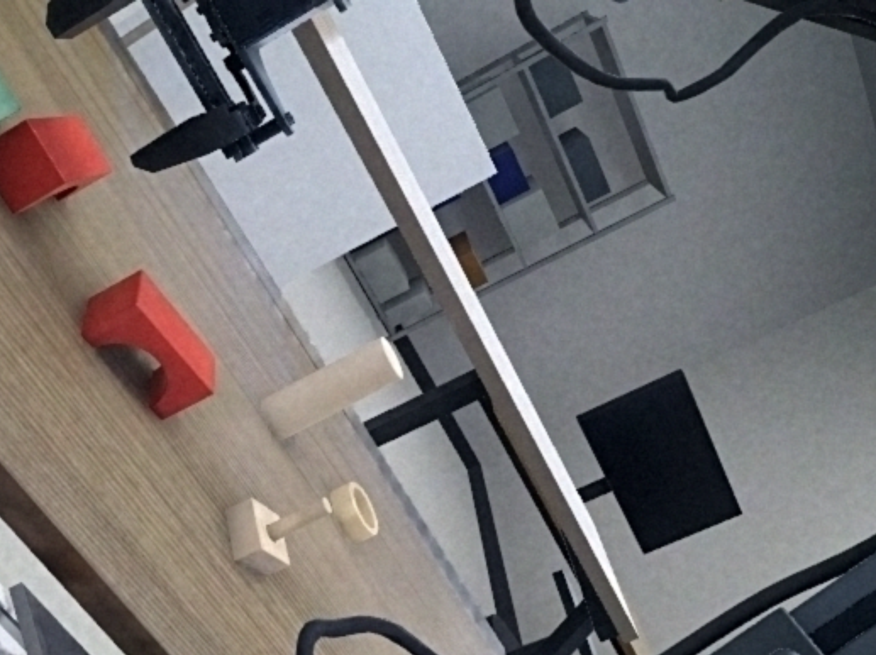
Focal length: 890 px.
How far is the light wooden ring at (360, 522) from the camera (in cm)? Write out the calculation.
True size: about 4.1 cm
Edge pixels: (340, 486), (366, 537)
Size in pixels = sqrt((366 - 340)^2 + (537 - 486)^2) = 57 px
Depth = focal length * true size / size in pixels = 890 * 4.1 / 57 = 64.0 cm
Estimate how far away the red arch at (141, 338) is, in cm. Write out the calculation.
True size: about 6.7 cm
Edge pixels: (102, 291), (195, 402)
Size in pixels = sqrt((195 - 102)^2 + (402 - 291)^2) = 145 px
Depth = focal length * true size / size in pixels = 890 * 6.7 / 145 = 41.1 cm
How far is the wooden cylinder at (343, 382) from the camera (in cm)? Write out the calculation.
True size: about 9.3 cm
Edge pixels: (266, 422), (395, 355)
Size in pixels = sqrt((395 - 266)^2 + (422 - 355)^2) = 145 px
Depth = focal length * true size / size in pixels = 890 * 9.3 / 145 = 57.1 cm
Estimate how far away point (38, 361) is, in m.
0.356
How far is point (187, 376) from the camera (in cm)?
41.8
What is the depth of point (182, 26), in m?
0.357
